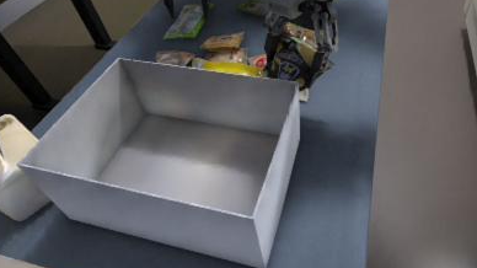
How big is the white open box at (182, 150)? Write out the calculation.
Physical size: about 31.5 cm
Endpoints: (59, 118), (290, 178)
Apparent size = sqrt((290 - 59)^2 + (178 - 118)^2) = 239 px
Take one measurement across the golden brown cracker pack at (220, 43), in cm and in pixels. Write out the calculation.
Physical size: about 8.8 cm
Endpoints: (199, 47), (240, 40)
Apparent size = sqrt((240 - 199)^2 + (47 - 40)^2) = 42 px
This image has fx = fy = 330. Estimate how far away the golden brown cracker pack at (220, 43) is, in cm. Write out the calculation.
Depth = focal length * physical size / apparent size = 330 * 8.8 / 42 = 69.1 cm
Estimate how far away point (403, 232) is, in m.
1.012
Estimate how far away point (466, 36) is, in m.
1.664
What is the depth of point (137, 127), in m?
0.575
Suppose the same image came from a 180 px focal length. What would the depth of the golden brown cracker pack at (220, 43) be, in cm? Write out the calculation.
Depth = focal length * physical size / apparent size = 180 * 8.8 / 42 = 37.7 cm
